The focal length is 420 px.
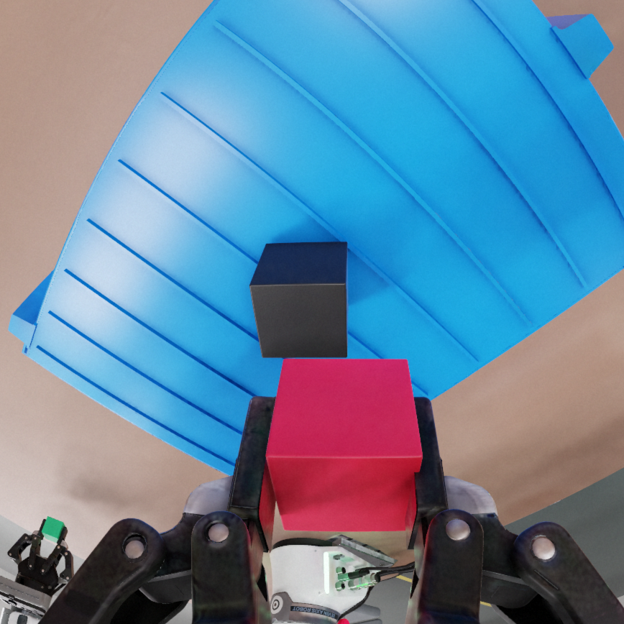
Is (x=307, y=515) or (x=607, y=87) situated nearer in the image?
(x=307, y=515)

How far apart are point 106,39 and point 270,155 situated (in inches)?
9.08

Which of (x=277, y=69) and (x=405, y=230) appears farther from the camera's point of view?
(x=405, y=230)

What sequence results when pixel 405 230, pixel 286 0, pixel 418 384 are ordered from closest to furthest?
pixel 286 0 < pixel 405 230 < pixel 418 384

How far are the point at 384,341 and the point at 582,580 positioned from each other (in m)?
0.16

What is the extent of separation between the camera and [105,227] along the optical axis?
183 mm

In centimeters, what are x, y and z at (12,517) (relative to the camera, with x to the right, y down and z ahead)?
(-80.8, 50.1, 82.0)

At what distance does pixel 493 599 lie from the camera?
0.07 metres

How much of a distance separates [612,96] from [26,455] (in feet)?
3.05

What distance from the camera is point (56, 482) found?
648 millimetres

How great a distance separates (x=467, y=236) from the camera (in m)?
0.17

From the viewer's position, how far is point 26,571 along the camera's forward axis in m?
0.52

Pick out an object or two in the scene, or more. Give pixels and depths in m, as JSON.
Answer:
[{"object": "black cube", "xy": [289, 308], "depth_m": 0.157}, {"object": "red cube", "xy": [341, 461], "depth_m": 0.088}]

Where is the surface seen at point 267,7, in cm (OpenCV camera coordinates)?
(-1.8, -11.2, 12.7)

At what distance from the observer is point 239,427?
25.8cm

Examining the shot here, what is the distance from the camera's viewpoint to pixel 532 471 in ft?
1.69

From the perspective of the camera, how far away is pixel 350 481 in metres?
0.09

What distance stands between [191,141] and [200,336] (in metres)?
0.10
